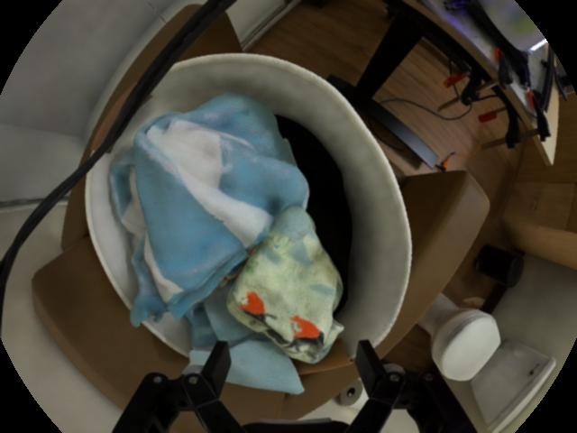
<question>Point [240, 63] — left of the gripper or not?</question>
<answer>yes</answer>
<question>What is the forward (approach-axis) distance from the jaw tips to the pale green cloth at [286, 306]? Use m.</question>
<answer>approximately 0.075 m</answer>
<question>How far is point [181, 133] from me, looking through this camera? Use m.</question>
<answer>approximately 0.175 m</answer>
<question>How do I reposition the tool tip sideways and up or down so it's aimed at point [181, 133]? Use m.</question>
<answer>0.103 m left / 0.165 m up</answer>
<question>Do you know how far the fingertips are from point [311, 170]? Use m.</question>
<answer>approximately 0.286 m</answer>
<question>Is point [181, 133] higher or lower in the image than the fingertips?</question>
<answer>higher</answer>
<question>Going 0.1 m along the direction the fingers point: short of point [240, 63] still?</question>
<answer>no</answer>
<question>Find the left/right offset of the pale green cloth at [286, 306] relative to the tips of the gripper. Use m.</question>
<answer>0.005 m left</answer>
